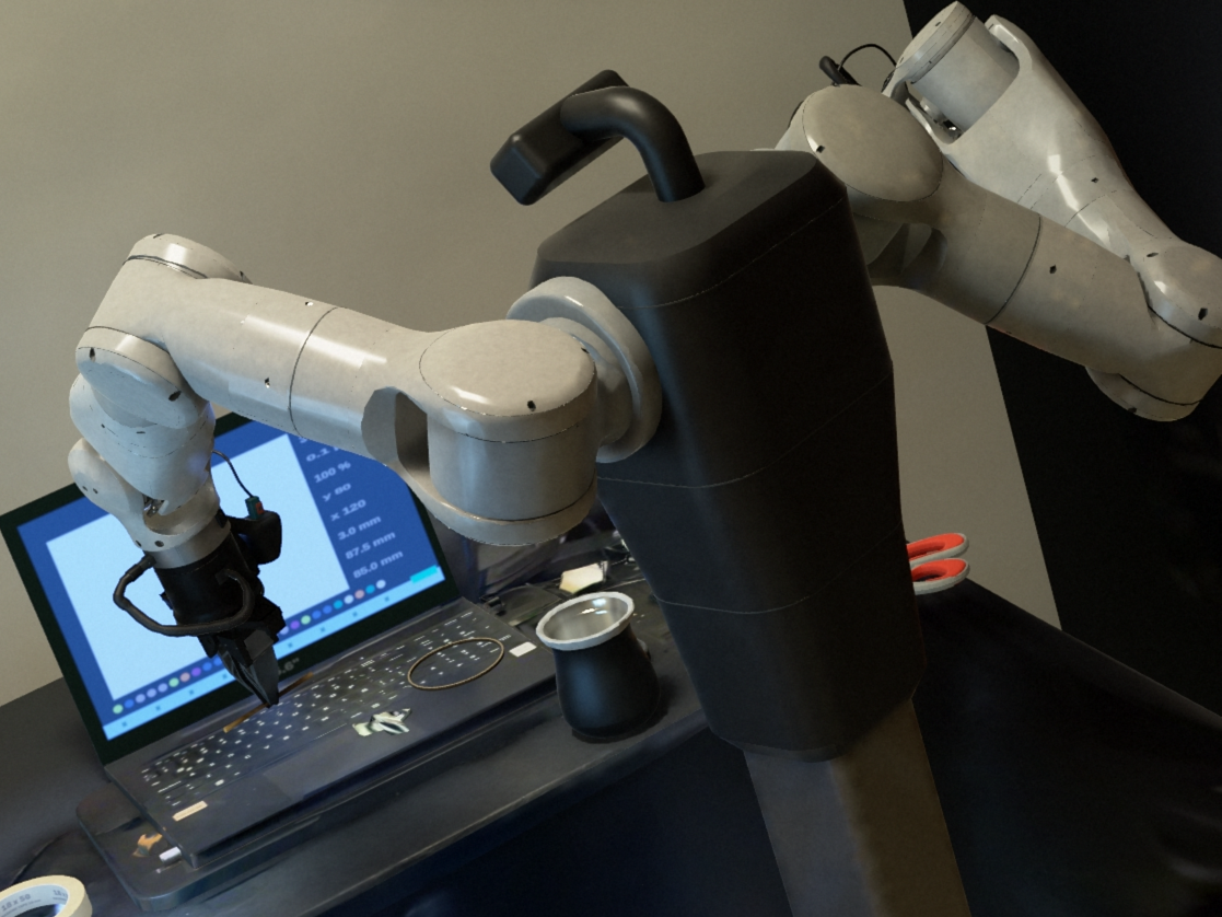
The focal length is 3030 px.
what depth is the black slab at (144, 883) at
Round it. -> roughly 2.5 m
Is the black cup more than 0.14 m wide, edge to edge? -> no
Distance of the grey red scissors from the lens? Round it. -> roughly 2.6 m
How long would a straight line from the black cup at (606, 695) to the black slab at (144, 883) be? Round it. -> roughly 0.4 m
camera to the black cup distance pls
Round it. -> roughly 2.5 m
